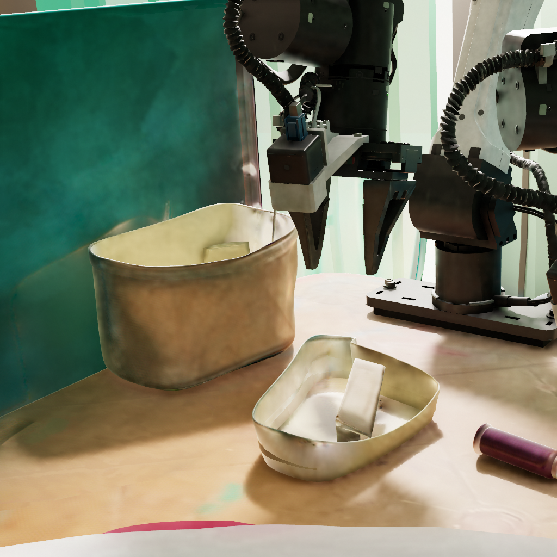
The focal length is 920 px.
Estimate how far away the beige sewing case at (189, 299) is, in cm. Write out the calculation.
Actual size: about 18.2 cm
Endpoints: (98, 328), (297, 265)
Apparent size = sqrt((297 - 98)^2 + (328 - 265)^2) = 209 px
Depth = focal length * actual size / apparent size = 920 * 18.2 / 209 = 80.1 cm
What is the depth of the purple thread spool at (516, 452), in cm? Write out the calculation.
Actual size: about 2.0 cm
Endpoints: (512, 465), (522, 437)
Apparent size = sqrt((522 - 512)^2 + (465 - 437)^2) = 30 px
Depth = focal length * actual size / apparent size = 920 * 2.0 / 30 = 61.3 cm
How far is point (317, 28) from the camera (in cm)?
61.9
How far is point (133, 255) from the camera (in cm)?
85.4
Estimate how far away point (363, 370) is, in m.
0.708
